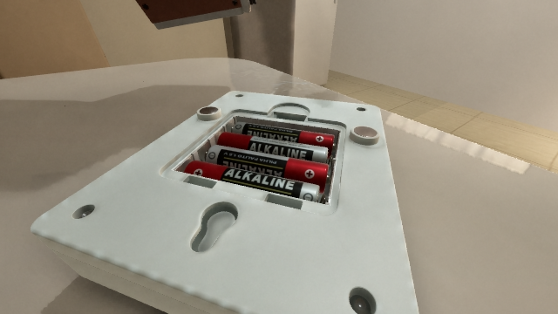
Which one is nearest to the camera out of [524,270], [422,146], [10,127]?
[524,270]

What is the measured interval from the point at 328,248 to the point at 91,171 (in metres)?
0.124

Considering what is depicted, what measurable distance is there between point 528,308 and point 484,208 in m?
0.039

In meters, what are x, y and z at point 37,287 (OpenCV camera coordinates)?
(-0.072, 0.039, 0.063)

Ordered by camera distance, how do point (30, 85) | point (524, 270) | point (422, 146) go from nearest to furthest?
point (524, 270) < point (422, 146) < point (30, 85)

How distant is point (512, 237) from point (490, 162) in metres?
0.053

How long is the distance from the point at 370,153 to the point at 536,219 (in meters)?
0.076

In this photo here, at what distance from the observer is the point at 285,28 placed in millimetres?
455

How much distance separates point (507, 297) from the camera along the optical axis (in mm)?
60

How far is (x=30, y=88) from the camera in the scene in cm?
21.6

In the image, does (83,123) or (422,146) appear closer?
(422,146)

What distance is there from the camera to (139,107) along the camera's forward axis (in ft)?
0.571

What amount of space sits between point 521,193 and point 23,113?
32.0cm

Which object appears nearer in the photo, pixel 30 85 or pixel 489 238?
pixel 489 238

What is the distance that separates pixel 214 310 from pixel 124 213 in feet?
0.103

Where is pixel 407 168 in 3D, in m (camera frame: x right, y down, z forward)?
(0.066, 0.006, 0.108)

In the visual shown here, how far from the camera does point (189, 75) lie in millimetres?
255

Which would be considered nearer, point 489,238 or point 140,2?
point 489,238

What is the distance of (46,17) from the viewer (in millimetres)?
995

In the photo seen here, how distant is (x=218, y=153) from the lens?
2.95 inches

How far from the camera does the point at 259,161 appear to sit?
71mm

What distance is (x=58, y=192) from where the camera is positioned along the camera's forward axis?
95 millimetres

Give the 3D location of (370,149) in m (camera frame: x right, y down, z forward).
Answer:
(0.031, -0.003, 0.072)
